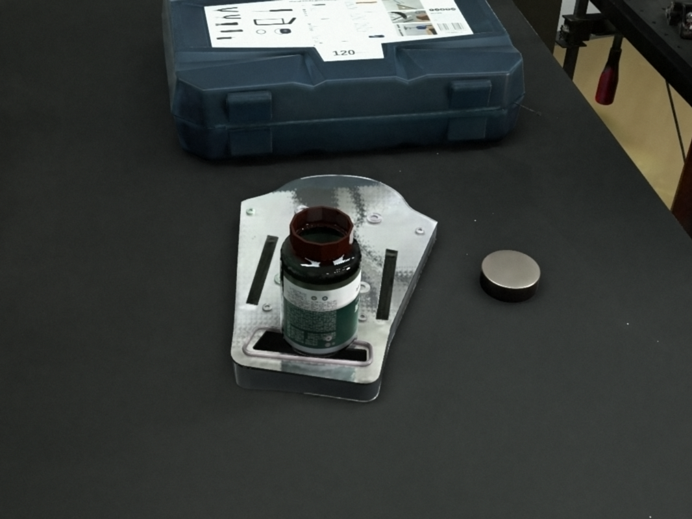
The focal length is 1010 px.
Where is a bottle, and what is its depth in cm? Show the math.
Location: (304, 317)
Opposite edges: (320, 206), (320, 357)
Apparent span = 357 - 206 = 151 px
Actual span ~ 12.2 cm
Distance from the camera = focal length * actual span / apparent span = 1010 * 12.2 / 151 = 81.6 cm
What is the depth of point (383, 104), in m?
1.05
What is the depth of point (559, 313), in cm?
91.4
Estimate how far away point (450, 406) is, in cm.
81.8
